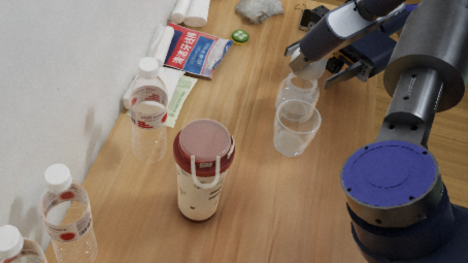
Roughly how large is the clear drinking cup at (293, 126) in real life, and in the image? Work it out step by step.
Actual span ≈ 10.2 cm
Edge pixels: (281, 152), (306, 102)
Span in the image = √((306 − 281)² + (152 − 102)²) = 56 px
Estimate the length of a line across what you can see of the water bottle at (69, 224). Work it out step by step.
Actual span ≈ 5.9 cm
Edge pixels: (46, 231), (91, 219)
Span in the image = √((91 − 46)² + (231 − 219)²) = 47 px
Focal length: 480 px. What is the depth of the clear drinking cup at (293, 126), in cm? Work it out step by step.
Distance from the camera = focal length × actual span / span in the image = 480 × 10.2 / 56 = 87.4 cm
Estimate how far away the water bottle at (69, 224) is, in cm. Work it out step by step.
Distance from the camera = focal length × actual span / span in the image = 480 × 5.9 / 47 = 60.3 cm
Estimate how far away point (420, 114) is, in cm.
40.5
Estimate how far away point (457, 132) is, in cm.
193.7
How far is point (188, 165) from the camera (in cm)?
65.8
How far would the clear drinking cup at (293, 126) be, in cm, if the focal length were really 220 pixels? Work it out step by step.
Distance from the camera = focal length × actual span / span in the image = 220 × 10.2 / 56 = 40.1 cm
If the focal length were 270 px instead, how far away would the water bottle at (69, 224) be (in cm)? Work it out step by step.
Distance from the camera = focal length × actual span / span in the image = 270 × 5.9 / 47 = 33.9 cm
